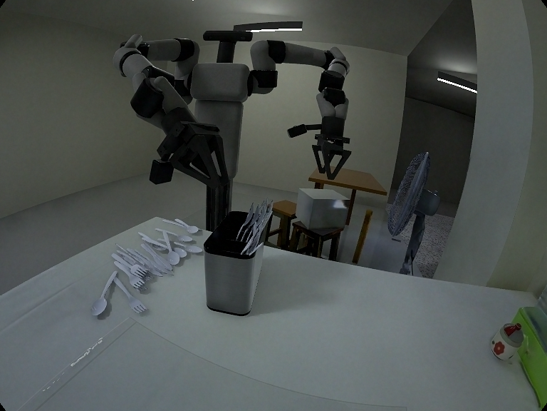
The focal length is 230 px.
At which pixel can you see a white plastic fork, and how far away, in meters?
[134,302], 0.352 meters

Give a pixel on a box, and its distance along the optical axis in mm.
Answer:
(326,208), 1498 mm

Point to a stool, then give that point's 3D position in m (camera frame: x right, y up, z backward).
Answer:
(315, 244), at (0.276, -0.253, -1.485)

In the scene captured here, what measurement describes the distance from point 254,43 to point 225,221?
0.60 m

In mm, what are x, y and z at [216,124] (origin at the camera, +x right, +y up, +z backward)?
(-194, 277, -748)

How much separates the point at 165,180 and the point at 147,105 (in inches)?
5.45

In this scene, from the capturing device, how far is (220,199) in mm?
968

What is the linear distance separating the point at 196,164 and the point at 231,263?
173mm

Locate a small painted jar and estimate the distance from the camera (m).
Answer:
[498, 341], 0.243 m

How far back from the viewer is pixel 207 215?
0.97m

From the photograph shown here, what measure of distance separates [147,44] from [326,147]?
1.871ft

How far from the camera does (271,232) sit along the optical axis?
2.02m

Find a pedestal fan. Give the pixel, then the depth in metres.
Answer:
(429, 203), 1.039 metres

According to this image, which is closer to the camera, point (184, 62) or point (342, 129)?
point (342, 129)

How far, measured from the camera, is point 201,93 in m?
0.69

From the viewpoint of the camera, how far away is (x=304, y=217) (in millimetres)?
1583

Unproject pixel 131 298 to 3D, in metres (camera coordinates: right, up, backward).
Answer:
(-0.267, -0.174, -0.356)

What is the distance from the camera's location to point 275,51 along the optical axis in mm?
659

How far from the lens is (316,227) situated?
5.008 ft

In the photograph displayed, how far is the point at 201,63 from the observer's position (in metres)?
0.66

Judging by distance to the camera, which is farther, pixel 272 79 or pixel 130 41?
pixel 272 79

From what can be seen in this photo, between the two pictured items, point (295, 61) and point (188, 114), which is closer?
point (188, 114)
